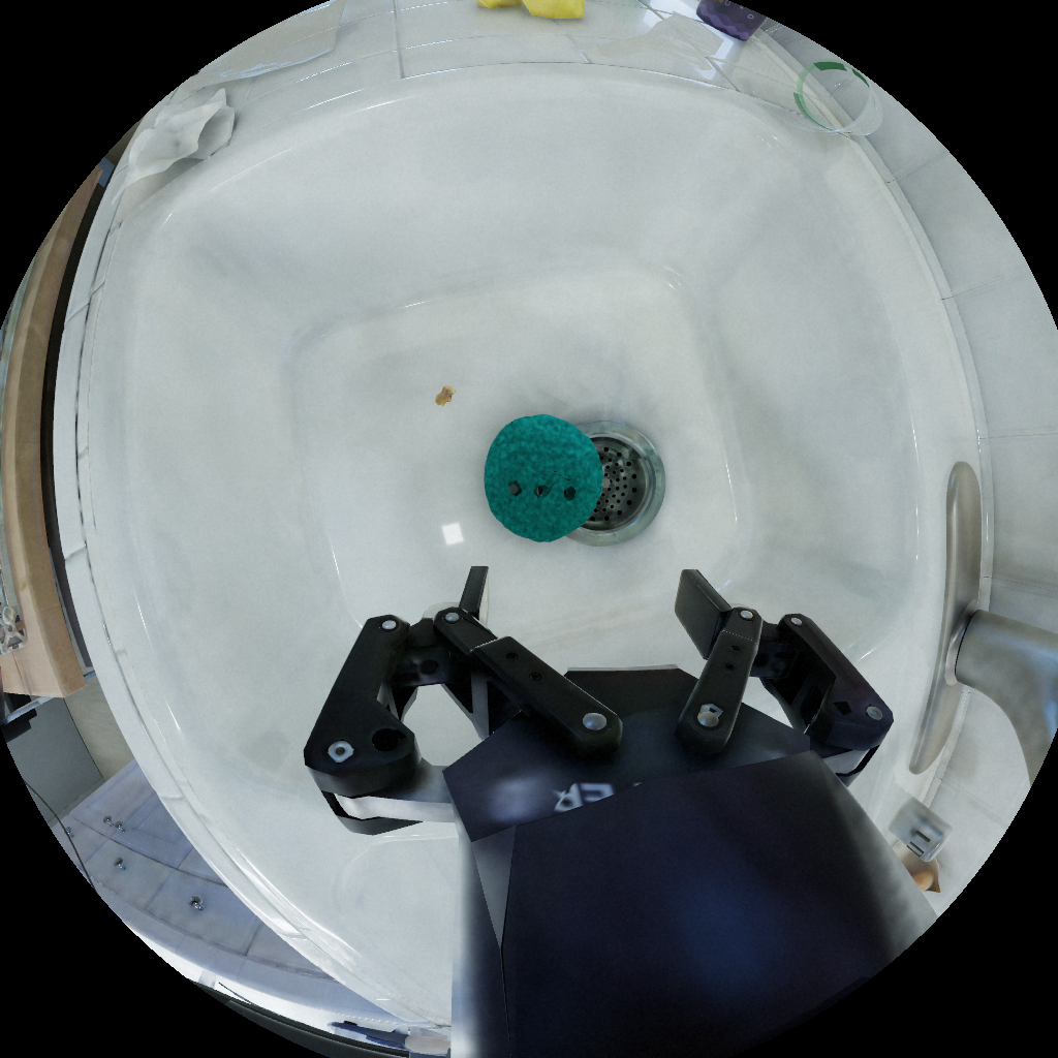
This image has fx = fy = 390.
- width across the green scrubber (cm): 8.9
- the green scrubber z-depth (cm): 28.5
